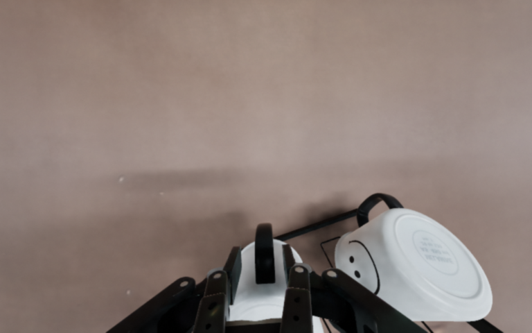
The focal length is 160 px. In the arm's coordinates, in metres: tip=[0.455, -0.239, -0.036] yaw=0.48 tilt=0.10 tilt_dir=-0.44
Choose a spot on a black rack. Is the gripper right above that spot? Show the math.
Black rack: at (281, 238)
Spot straight below the gripper: (262, 234)
Offset right in the picture ≈ 0.030 m
Offset up in the picture ≈ -0.044 m
Picture right, in the arm's axes = (cos(yaw), sin(yaw)) = (cos(0.48), sin(0.48)) = (0.887, 0.462)
Picture up, in the arm's axes = (-sin(yaw), cos(yaw)) = (-0.462, 0.887)
Move = offset right · picture right + offset up · picture up = 0.030 · (0.887, 0.462) + (-0.044) · (-0.462, 0.887) = (0.047, -0.025) m
New position = tip + move = (0.455, -0.239) + (0.047, -0.025) = (0.502, -0.264) m
Length of the move = √(0.047² + (-0.025)²) = 0.053 m
Lined up (within 0.02 m)? 0.053 ≥ 0.02, so no
